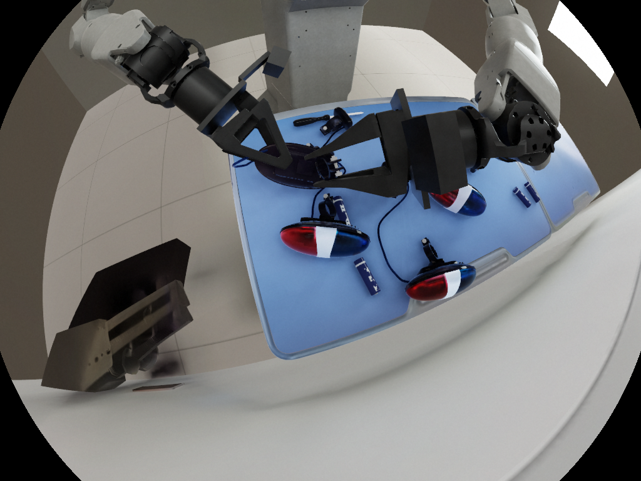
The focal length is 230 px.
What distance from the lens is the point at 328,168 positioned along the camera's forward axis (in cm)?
20.3

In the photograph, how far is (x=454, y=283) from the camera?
0.245m

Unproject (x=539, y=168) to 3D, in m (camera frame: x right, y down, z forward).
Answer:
(0.226, -0.075, 0.158)

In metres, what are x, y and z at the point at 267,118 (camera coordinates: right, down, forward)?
(-0.054, -0.125, 0.212)

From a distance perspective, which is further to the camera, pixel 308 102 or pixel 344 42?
pixel 308 102

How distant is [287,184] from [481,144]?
0.215m

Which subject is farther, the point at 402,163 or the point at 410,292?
the point at 410,292

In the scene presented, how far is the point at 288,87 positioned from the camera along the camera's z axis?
47.6 cm

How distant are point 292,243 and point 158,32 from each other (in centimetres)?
29.8

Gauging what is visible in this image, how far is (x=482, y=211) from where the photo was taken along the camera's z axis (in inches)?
11.75

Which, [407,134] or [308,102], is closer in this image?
[407,134]

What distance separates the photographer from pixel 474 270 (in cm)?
25.7

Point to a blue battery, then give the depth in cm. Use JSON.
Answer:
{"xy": [372, 285], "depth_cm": 28.1}

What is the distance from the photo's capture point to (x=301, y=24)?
1.049 feet

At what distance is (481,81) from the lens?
0.609 ft

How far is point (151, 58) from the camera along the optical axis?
148mm

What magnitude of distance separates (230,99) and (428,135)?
181 millimetres

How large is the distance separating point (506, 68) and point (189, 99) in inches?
12.84
